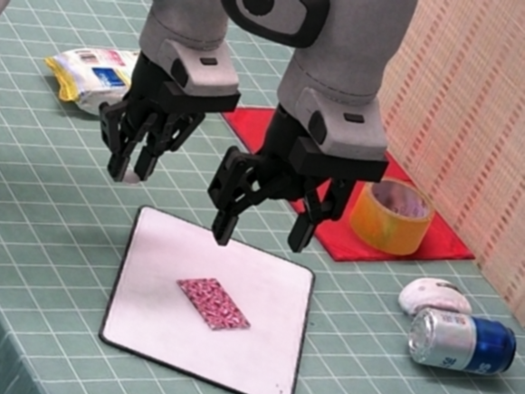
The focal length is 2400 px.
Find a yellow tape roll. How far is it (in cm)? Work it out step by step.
Location: (378, 210)
Edge pixels: (357, 198), (425, 232)
Apparent size = √((425 - 357)² + (232 - 198)²) = 76 px
Physical size ≈ 9.4 cm
Depth = focal length · physical size / apparent size = 2400 · 9.4 / 76 = 296.8 cm
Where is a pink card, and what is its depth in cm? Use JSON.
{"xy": [215, 299], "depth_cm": 275.3}
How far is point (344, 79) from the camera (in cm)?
221.7
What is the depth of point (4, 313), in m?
2.597
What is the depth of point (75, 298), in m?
2.668
